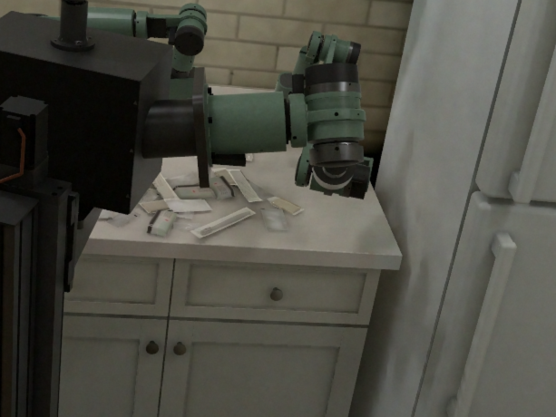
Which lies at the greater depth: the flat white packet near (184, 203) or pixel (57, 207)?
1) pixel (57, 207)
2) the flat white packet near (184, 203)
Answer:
2
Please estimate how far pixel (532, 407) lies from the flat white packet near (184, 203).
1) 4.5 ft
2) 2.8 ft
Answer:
2
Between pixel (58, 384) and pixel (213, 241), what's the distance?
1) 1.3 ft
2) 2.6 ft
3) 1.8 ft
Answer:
3
